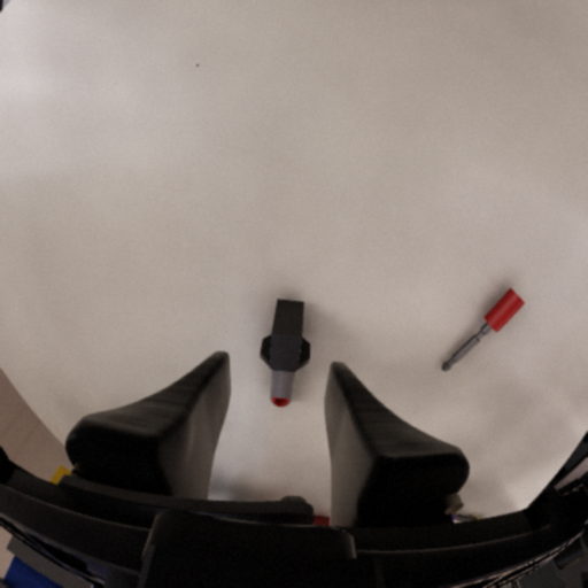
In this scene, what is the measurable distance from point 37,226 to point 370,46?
0.222 metres

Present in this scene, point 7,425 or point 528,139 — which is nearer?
point 528,139

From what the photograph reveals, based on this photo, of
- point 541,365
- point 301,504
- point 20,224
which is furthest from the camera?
point 541,365

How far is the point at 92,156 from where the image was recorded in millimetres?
120

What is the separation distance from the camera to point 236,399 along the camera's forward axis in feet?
0.627

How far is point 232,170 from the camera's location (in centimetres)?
12.5

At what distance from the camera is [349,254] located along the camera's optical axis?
0.461 ft

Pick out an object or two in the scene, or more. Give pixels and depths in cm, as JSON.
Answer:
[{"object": "kingpin", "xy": [283, 338], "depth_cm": 12.9}, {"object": "red gray rod", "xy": [502, 314], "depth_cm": 13.7}]

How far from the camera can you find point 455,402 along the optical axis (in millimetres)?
187

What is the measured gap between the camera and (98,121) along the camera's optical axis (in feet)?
0.364

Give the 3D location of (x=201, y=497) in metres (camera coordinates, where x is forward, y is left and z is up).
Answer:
(0.068, 0.027, -0.060)

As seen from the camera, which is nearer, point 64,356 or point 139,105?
point 139,105

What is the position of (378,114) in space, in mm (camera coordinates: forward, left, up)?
(109, -38, 81)

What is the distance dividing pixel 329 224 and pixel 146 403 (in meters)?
0.108

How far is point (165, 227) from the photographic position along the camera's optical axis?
0.138 m

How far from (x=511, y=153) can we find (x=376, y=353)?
5.48 inches

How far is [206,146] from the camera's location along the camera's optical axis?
0.119 meters
